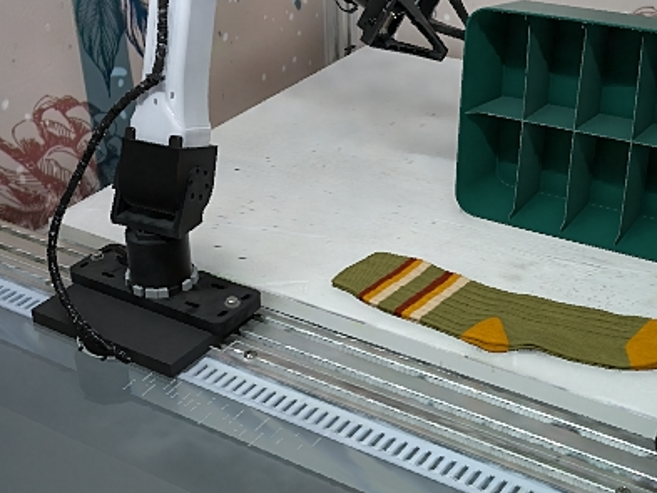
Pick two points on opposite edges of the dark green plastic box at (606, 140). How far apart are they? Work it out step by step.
Actual size ~ 24.4 cm
Edge pixels: (589, 245), (628, 13)
Apparent size = sqrt((628 - 589)**2 + (245 - 13)**2) = 235 px
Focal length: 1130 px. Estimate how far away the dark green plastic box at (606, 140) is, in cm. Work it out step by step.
Depth = focal length * actual size / apparent size = 1130 * 24.4 / 235 = 117.3 cm
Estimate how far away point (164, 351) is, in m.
1.016
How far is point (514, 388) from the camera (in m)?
0.994
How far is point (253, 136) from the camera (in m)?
1.485
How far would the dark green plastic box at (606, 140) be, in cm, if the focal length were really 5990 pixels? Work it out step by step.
Depth = focal length * actual size / apparent size = 5990 * 24.4 / 235 = 621.9 cm
